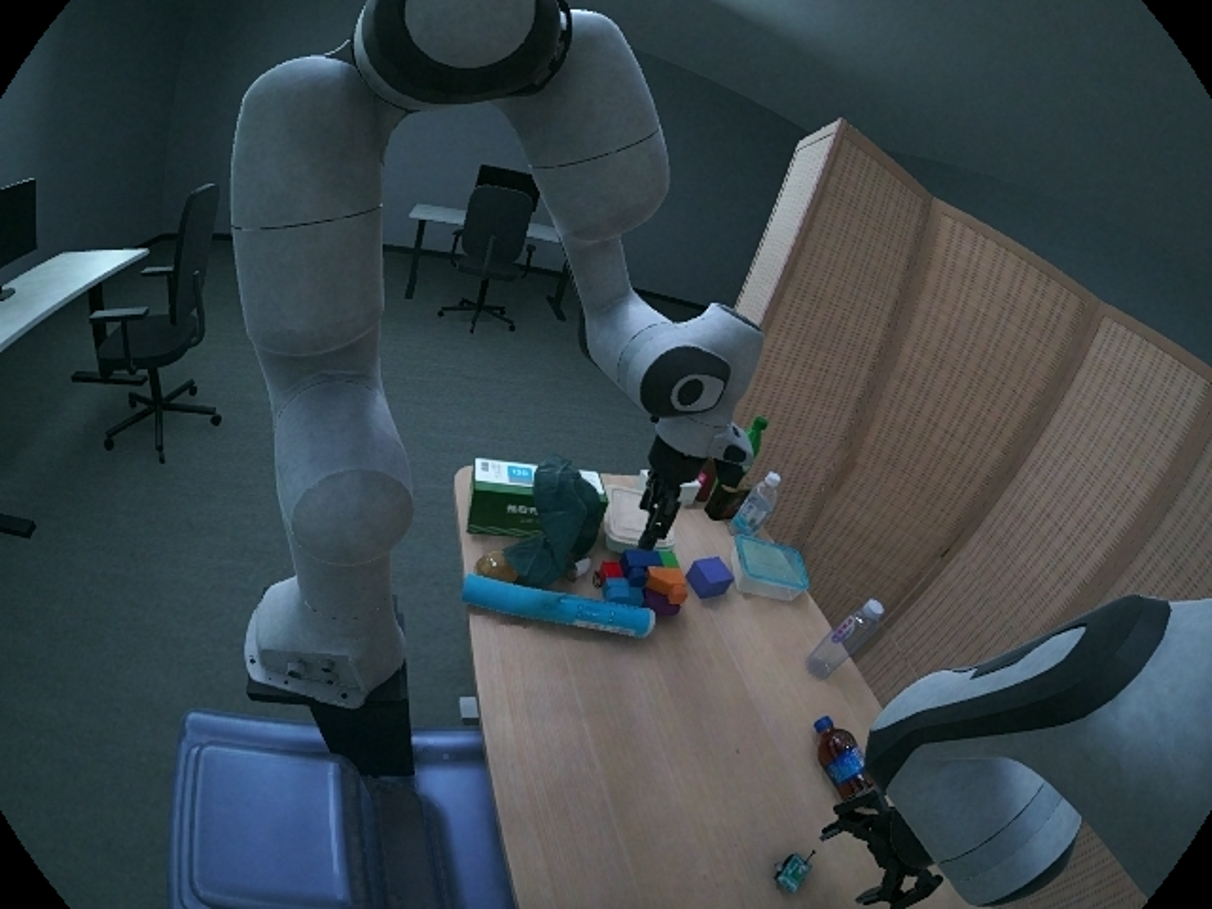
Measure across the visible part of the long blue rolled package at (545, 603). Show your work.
True size ≈ 29.0 cm
Edges: (464, 588), (653, 625)
Size in the image = √((653 − 464)² + (625 − 588)²) = 193 px
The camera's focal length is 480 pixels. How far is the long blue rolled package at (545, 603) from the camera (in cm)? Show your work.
Depth = focal length × true size / size in the image = 480 × 29.0 / 193 = 72.1 cm
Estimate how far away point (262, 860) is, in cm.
27.2
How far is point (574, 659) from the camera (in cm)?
66.3
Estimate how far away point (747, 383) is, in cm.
54.7
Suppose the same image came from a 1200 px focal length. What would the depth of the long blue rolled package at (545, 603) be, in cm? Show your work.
Depth = focal length × true size / size in the image = 1200 × 29.0 / 193 = 180.3 cm
